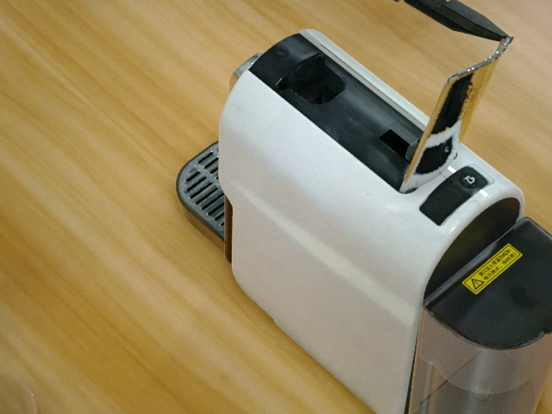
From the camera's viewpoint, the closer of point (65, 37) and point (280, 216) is point (280, 216).
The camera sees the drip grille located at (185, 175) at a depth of 1.43 m.
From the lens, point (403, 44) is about 1.55 m away.
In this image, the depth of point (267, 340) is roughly 1.38 m.
